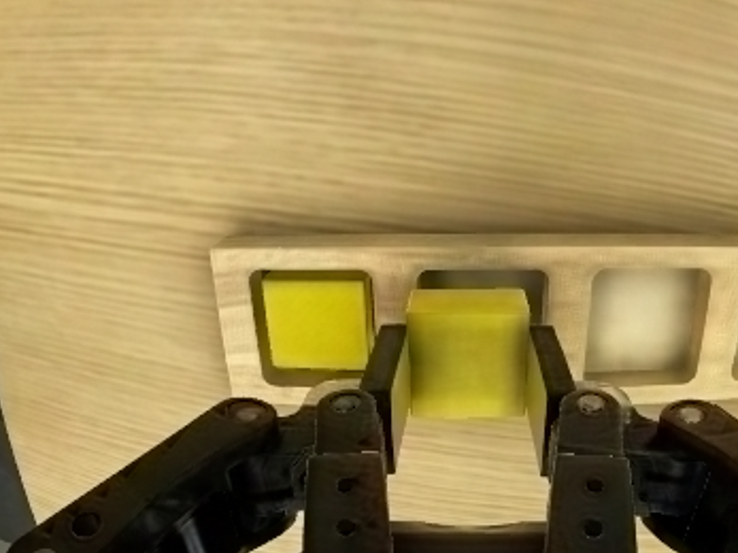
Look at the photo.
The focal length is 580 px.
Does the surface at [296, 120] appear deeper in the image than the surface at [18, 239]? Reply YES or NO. NO
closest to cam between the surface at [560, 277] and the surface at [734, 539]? surface at [734, 539]
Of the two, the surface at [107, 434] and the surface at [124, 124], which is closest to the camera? surface at [124, 124]
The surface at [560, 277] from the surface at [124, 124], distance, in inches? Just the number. 5.8
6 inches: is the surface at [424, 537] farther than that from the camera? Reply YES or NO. NO
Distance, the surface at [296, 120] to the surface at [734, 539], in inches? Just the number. 6.1
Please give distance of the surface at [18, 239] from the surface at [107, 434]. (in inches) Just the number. 3.5
